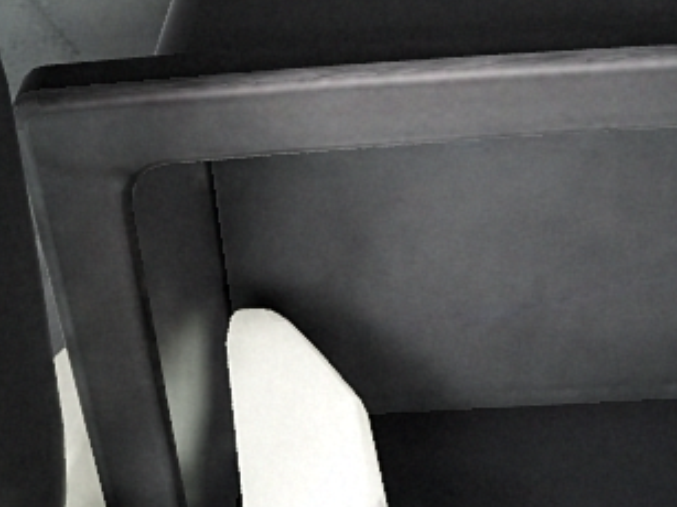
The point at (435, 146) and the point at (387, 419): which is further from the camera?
the point at (387, 419)

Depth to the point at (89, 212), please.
12.4 centimetres

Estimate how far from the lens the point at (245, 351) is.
15.4 centimetres

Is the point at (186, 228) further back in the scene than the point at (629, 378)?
nope

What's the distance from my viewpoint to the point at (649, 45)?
11.4 centimetres

